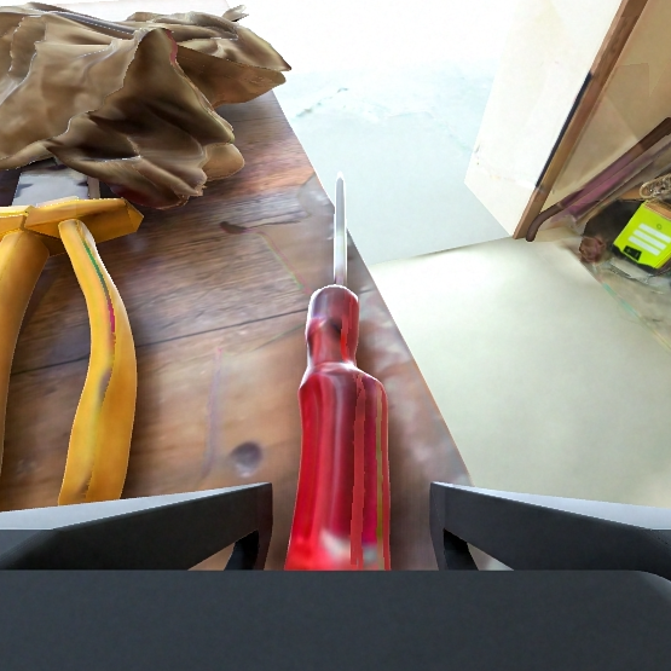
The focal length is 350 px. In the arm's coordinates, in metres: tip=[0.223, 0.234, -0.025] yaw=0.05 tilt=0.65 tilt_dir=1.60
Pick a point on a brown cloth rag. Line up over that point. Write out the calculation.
Brown cloth rag: pixel (40, 100)
Going straight down, the gripper lands at: (350, 511)
Gap right in the picture ≈ -0.154 m
Gap up in the picture ≈ 0.176 m
Picture right, in the arm's axes = (cos(yaw), sin(yaw)) = (cos(0.05), sin(0.05)) = (0.999, 0.050)
Picture up, in the arm's axes = (-sin(yaw), cos(yaw)) = (-0.050, 0.999)
Move = gap right × picture right + gap up × picture up = -0.154 × (0.999, 0.050) + 0.176 × (-0.050, 0.999) = (-0.163, 0.168) m
Target = tip + move = (0.223, 0.234) + (-0.163, 0.168) = (0.060, 0.402) m
Length of the move = √((-0.163)² + 0.168²) = 0.234 m
Lined up already (within 0.02 m)? 0.234 ≥ 0.02, so no
